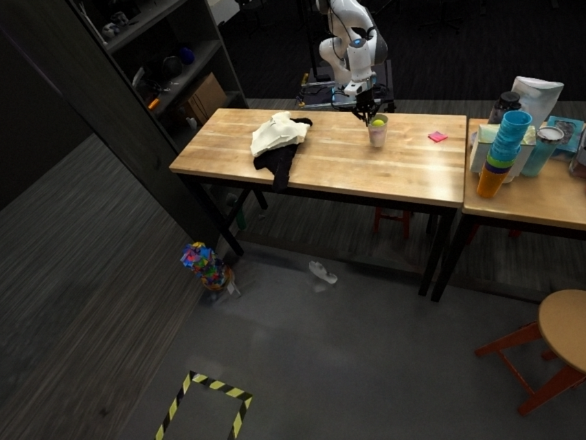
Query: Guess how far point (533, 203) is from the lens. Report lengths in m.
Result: 1.03 metres.
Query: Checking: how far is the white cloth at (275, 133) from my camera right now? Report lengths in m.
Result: 1.48 metres.
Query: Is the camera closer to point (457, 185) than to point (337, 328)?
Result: Yes.
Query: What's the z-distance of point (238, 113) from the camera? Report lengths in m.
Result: 1.92 metres.
